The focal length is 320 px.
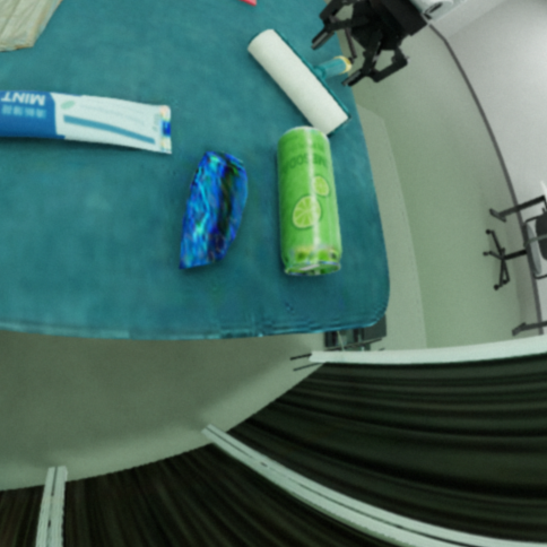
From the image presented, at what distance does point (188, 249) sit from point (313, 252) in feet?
0.347

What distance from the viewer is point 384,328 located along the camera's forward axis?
58.45 inches

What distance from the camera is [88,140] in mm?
215

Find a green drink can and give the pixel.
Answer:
[321, 248]

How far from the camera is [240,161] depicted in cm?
29.8

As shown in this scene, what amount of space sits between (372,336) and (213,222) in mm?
1301

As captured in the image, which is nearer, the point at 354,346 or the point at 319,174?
the point at 319,174

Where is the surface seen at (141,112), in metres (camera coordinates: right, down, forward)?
(-0.124, -0.145, 0.248)

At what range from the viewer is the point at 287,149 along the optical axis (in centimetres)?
29.8

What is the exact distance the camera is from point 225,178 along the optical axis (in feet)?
0.884

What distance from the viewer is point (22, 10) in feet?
0.575

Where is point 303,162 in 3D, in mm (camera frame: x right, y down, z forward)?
(29, -106, 288)

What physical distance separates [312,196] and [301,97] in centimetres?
16.0

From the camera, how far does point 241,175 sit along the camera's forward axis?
0.286 m

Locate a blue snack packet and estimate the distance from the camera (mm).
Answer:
[202, 240], 252 mm

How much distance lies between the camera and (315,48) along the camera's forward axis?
37.1cm

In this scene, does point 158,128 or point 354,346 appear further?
point 354,346

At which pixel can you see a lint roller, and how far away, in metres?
(318, 95), 0.342 metres

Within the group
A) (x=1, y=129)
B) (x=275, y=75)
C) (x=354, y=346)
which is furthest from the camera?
(x=354, y=346)

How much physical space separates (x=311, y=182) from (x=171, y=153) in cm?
13.3
